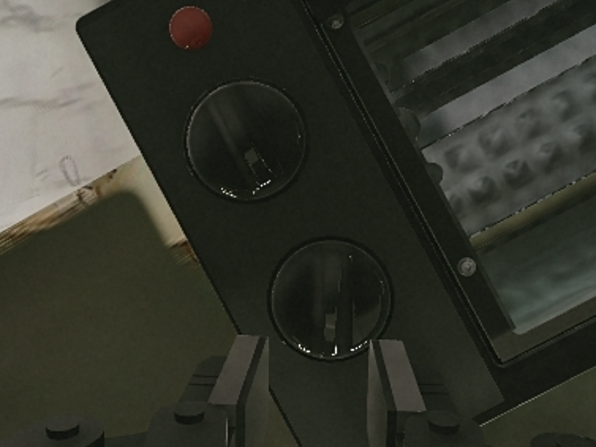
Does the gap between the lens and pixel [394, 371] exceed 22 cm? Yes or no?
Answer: no
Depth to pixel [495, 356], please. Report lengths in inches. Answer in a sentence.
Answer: The camera is separated from pixel [495, 356] by 9 in.
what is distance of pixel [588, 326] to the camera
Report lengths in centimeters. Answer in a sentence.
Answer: In this image, the depth of pixel [588, 326] is roughly 22 cm.
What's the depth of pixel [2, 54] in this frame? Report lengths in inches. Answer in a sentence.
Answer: Pixel [2, 54] sits 10 in from the camera.
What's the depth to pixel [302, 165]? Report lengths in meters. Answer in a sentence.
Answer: From the lens, pixel [302, 165] is about 0.21 m away.
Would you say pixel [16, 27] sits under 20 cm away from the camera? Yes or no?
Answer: no
